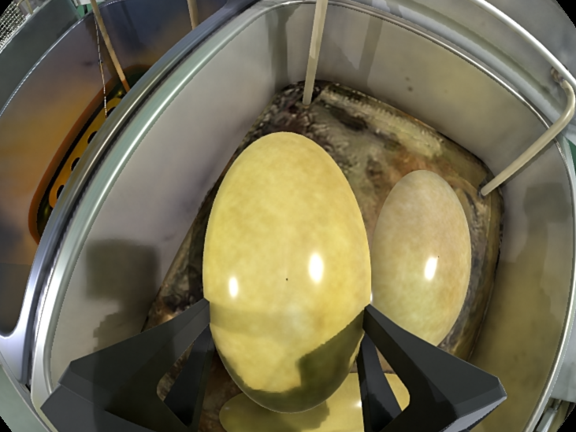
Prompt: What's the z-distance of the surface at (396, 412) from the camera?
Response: Around 6.7 centimeters.

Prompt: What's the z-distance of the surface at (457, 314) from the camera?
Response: Around 12.9 centimeters.

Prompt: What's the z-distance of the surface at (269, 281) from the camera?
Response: Around 8.5 centimeters.

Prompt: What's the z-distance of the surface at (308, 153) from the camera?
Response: Around 10.4 centimeters.

